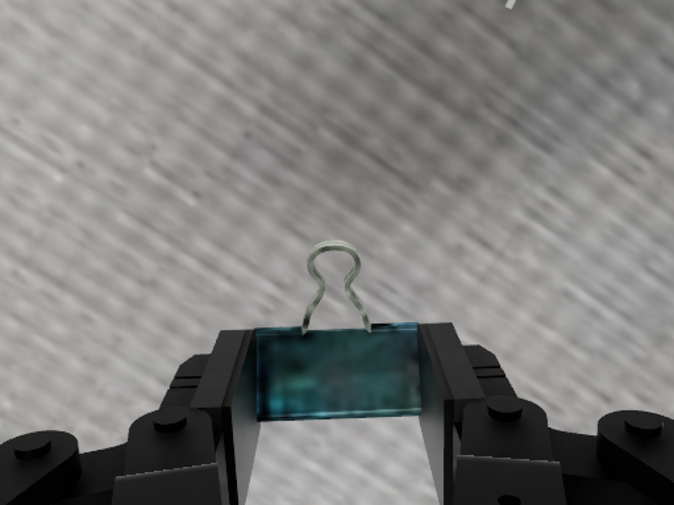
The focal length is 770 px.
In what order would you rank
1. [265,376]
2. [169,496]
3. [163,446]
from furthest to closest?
[265,376]
[163,446]
[169,496]

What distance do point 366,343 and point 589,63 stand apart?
0.116m

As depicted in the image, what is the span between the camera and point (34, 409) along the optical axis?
0.805 ft

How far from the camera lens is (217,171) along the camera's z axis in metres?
0.225

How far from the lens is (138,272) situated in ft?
0.766

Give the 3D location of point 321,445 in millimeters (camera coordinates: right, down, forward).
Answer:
(-5, 63, 250)

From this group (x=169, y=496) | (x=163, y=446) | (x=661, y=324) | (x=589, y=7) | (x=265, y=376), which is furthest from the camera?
(x=661, y=324)

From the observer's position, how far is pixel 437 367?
132 mm

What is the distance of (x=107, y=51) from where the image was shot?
8.50 inches

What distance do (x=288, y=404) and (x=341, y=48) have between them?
0.109 metres

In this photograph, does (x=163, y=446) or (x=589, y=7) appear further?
(x=589, y=7)

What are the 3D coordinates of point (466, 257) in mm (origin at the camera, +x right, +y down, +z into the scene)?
(39, 1, 233)

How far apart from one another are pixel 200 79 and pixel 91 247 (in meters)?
0.061

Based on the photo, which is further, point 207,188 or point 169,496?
point 207,188

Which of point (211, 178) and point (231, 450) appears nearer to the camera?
point (231, 450)

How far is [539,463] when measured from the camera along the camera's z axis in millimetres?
91

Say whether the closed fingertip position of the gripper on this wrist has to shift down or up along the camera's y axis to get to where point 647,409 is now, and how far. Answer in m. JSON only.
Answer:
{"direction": "down", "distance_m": 0.025}

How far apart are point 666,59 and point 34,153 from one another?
0.602 ft

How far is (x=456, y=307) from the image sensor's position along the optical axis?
23.8cm

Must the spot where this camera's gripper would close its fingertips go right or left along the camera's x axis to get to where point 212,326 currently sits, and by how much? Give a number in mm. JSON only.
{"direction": "left", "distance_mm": 39}

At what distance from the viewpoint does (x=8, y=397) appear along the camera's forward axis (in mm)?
244

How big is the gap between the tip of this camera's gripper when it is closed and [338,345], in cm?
0.8

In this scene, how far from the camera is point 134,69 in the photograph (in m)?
0.217

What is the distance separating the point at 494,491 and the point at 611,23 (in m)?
0.170

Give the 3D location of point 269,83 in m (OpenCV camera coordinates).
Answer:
(-0.019, -0.048, 0.219)

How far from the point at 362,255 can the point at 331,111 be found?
0.044 metres

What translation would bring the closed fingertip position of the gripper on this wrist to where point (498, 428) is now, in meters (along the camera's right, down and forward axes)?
(0.023, -0.001, -0.044)
